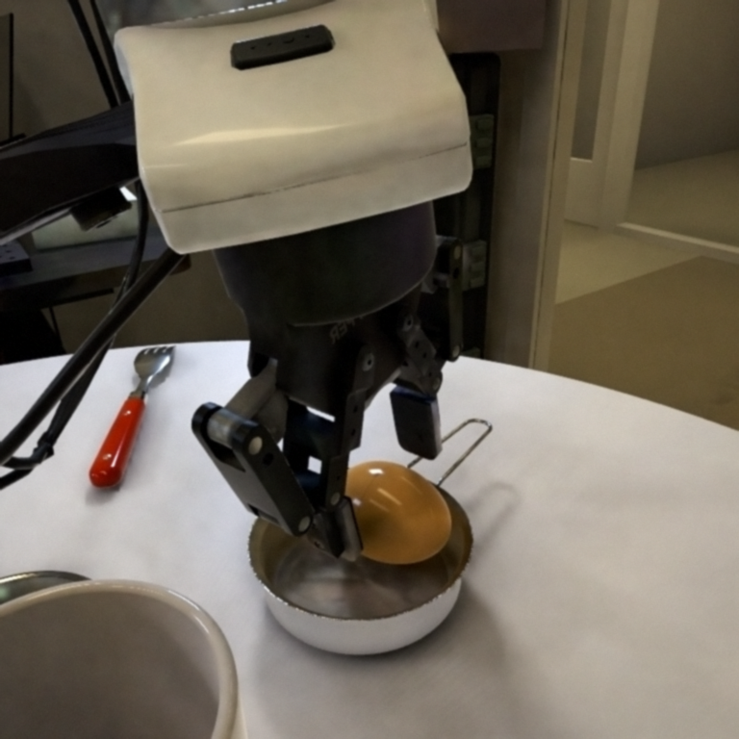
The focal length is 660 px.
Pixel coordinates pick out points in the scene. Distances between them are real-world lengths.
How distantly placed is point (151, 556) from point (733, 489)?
0.306 metres

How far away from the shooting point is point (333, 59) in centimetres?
13.0

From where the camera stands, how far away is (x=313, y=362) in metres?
0.218

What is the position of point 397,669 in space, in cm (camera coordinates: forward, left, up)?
(25.9, -1.1, -11.9)

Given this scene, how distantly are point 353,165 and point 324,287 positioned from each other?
2.89 inches

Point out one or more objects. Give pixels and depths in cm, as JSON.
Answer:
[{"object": "fork", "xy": [103, 470], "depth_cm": 36.5}]

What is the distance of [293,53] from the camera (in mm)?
131

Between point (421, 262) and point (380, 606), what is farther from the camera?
point (380, 606)

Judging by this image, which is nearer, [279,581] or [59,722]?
[59,722]

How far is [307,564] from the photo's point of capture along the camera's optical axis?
0.311m

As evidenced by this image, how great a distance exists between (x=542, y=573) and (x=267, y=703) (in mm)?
134

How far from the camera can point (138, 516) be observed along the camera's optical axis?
34.8 centimetres

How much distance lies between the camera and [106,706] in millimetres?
190

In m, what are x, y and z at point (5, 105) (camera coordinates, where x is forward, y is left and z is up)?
(1.209, 0.671, 0.487)

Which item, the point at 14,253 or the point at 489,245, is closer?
the point at 14,253

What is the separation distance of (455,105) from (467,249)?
4.691ft

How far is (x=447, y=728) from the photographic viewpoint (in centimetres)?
23.6

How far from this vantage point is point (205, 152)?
0.119 meters
